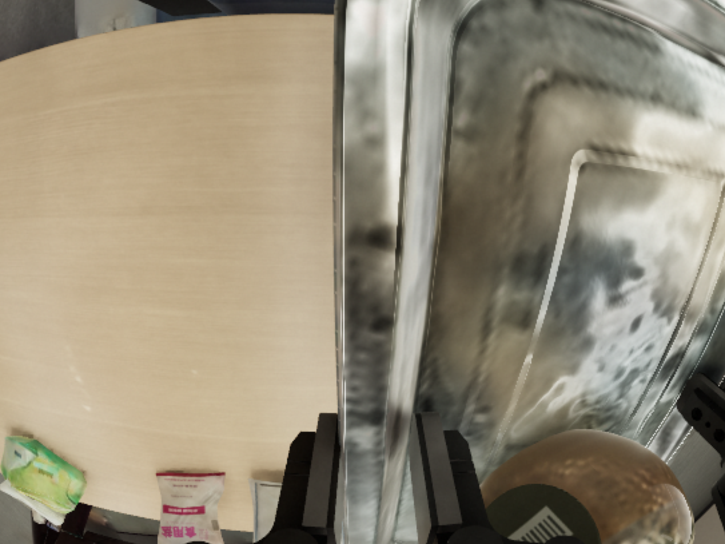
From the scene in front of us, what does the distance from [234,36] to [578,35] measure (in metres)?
0.253

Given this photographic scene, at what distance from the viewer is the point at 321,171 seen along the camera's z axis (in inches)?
11.27

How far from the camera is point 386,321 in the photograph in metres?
0.070

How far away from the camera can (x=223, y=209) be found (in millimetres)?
291

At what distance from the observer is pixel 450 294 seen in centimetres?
8.7

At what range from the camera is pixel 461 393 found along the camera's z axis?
0.104 metres

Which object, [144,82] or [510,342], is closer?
[510,342]

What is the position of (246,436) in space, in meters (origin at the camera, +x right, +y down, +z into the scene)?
(-0.136, 0.193, 0.408)

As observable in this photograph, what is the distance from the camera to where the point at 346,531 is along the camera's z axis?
11.1 centimetres

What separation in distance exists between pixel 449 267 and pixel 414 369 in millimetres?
27

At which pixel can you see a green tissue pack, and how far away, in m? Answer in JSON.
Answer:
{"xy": [20, 456], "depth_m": 0.360}

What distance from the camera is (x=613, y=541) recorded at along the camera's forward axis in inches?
2.88

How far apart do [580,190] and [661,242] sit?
0.042 m

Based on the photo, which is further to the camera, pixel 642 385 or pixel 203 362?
pixel 203 362

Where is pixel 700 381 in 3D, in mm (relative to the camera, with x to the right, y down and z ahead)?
(153, 51, 121)

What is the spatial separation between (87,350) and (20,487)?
0.306 m

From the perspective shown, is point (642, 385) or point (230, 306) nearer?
point (642, 385)

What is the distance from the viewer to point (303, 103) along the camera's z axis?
0.262 m
